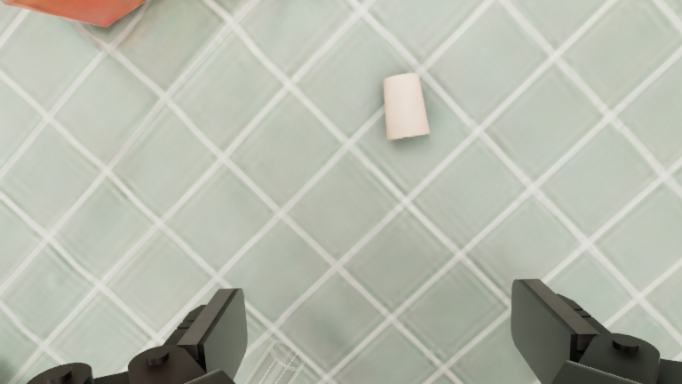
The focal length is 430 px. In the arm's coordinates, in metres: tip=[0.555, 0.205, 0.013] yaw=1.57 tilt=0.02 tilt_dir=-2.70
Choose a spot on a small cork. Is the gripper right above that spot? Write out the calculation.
Small cork: at (412, 113)
Where the gripper would land: (370, 243)
Error right in the picture ≈ 0.020 m
Error up in the picture ≈ 0.063 m
Picture right, in the arm's axes = (cos(yaw), sin(yaw)) = (cos(1.57), sin(1.57)) = (0.001, 1.000)
Picture up, in the arm's axes = (-sin(yaw), cos(yaw)) = (-1.000, 0.001)
Move = error right · picture right + error up · picture up = 0.020 · (0.001, 1.000) + 0.063 · (-1.000, 0.001) = (-0.063, 0.020) m
Goal = tip + move = (0.555, 0.205) + (-0.063, 0.020) = (0.492, 0.225) m
Length of the move = √((-0.063)² + 0.020²) = 0.066 m
Lined up (within 0.02 m)? 0.066 ≥ 0.02, so no
